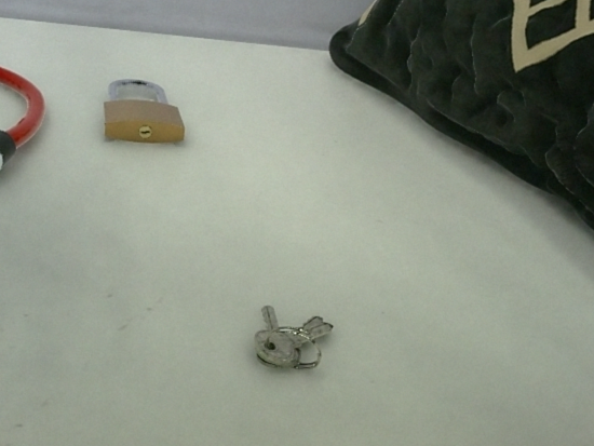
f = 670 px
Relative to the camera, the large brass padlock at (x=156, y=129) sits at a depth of 49 centimeters.
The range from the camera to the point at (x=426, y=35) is 60 centimeters.
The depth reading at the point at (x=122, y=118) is 48 centimeters.
